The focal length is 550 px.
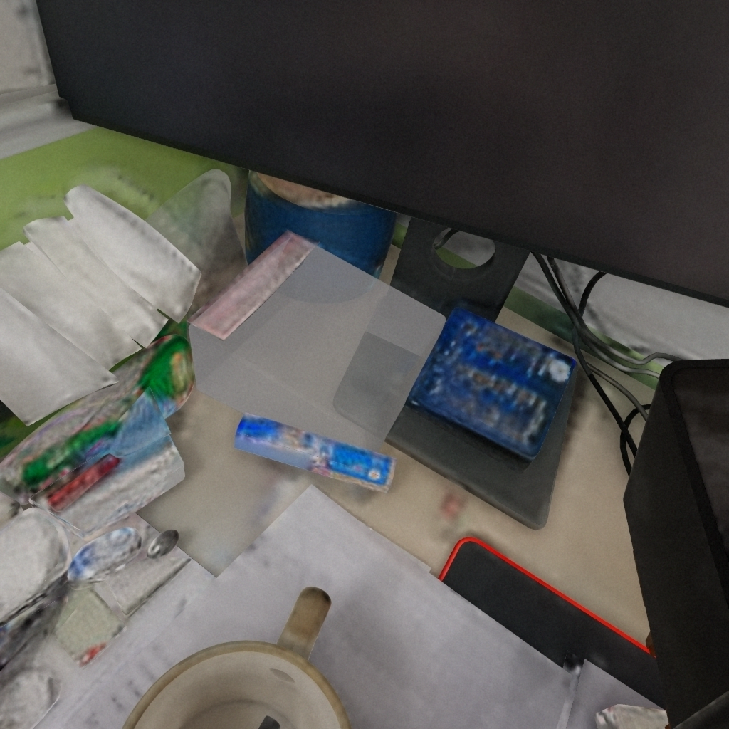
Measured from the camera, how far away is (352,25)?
278 mm

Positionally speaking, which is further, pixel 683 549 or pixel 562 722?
pixel 562 722

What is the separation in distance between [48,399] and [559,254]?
1.030ft

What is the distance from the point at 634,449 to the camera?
0.451m

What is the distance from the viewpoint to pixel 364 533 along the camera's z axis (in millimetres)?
360

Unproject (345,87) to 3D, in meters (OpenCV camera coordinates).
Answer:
(-0.010, -0.151, 0.302)

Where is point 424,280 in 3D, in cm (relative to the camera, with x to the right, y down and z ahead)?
(5.0, -6.9, 46.0)

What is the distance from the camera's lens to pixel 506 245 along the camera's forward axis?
421 millimetres

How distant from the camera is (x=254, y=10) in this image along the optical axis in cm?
28.3

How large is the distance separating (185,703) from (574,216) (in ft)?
1.066

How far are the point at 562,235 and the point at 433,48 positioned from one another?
0.434ft

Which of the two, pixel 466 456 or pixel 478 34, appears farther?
pixel 466 456

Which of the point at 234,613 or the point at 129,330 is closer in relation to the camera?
the point at 234,613

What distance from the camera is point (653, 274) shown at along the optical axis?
34.5 centimetres

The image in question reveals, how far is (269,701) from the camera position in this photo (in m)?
0.276

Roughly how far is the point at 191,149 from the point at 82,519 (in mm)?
234

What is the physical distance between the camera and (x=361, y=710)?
11.55 inches
